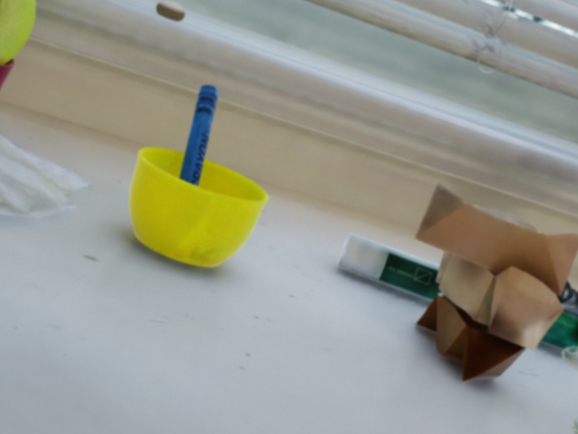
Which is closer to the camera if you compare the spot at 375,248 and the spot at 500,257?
the spot at 500,257
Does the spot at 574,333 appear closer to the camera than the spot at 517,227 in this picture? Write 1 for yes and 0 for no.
0
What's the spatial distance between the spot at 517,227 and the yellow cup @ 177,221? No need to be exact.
roughly 0.14 m
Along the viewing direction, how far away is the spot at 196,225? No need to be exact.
roughly 0.59 m
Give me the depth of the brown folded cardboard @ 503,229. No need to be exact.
roughly 0.59 m
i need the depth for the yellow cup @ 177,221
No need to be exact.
roughly 0.59 m
